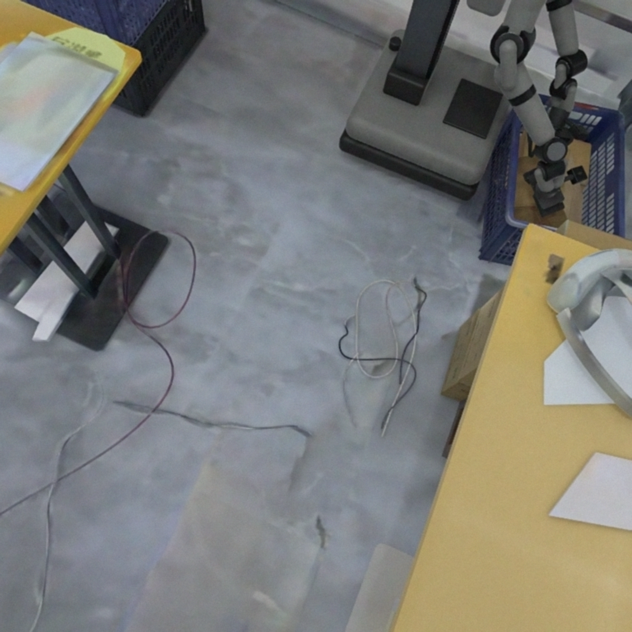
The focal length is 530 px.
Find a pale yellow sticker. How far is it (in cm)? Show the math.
Position in the image: (100, 46)
Edges: (63, 30), (124, 60)
Span in the image = √((124 - 63)² + (60 - 30)²) = 68 px
True span ≈ 14.1 cm
Distance = focal length · true span / span in the image = 530 · 14.1 / 68 = 109.9 cm
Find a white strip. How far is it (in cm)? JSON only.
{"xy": [60, 299], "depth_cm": 157.8}
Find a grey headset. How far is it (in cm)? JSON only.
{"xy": [609, 267], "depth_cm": 87.4}
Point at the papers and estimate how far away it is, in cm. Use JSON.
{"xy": [34, 111], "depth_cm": 98.4}
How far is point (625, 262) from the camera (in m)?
0.881
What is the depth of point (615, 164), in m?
1.644
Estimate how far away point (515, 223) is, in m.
1.524
